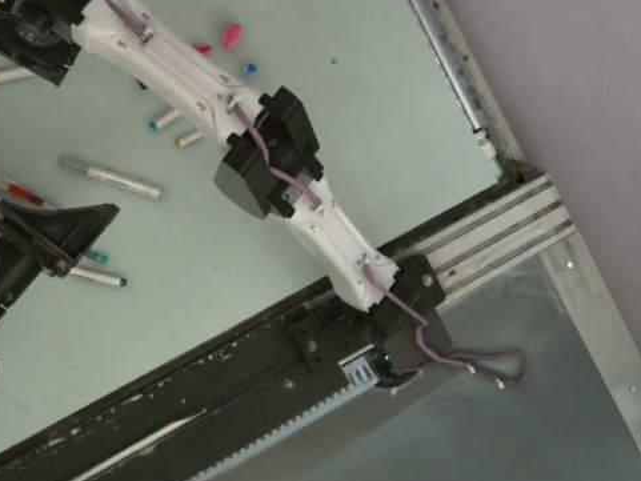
From where this photo was taken, how far away is the white pen at pixel x=140, y=187 (feet)? Answer: 4.3 ft.
From where this photo was taken, how far away is the point at x=453, y=447 (feet)? Answer: 4.6 ft.
From where this photo was taken, how far away is the point at x=557, y=180 (feet)? Answer: 4.7 ft.
From where this photo was taken, how far away is the point at x=91, y=265 (feet)? Answer: 4.3 ft.
From where this photo was taken, how far away is the point at x=521, y=221 (feet)? Answer: 4.8 ft.
From where this photo was taken, how far away is the point at x=79, y=276 (feet)? Answer: 4.3 ft.
Straight-line distance, the white pen at pixel x=140, y=187 to the point at x=91, y=265 (feet)? Answer: 0.4 ft.
In this picture, how far from the camera is the point at x=617, y=157 (feet)? Answer: 4.2 ft.
